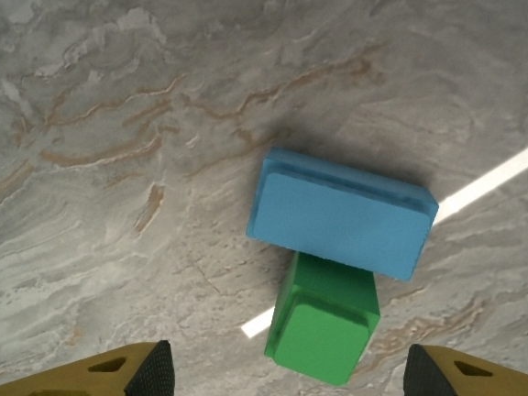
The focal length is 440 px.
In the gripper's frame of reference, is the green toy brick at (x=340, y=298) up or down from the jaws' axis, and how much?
Down 2.4 cm.
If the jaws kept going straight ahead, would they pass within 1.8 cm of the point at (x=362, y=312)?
Nope.
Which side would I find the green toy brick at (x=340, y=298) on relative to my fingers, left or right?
Right.
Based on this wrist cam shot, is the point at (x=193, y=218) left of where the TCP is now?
Yep.
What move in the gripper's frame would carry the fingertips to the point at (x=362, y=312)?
Right 2.4 cm / down 2.7 cm / forward 4.4 cm.
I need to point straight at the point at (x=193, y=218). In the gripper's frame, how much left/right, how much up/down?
Left 4.1 cm / down 1.8 cm.
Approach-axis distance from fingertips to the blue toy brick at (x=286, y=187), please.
About 6.6 cm.
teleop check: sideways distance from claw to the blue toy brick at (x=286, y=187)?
Left 0.2 cm.
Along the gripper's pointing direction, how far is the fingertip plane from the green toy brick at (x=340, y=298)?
About 4.7 cm.
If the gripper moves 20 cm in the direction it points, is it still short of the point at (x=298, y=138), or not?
Nope.
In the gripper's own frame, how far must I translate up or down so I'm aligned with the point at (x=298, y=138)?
Up 1.8 cm.
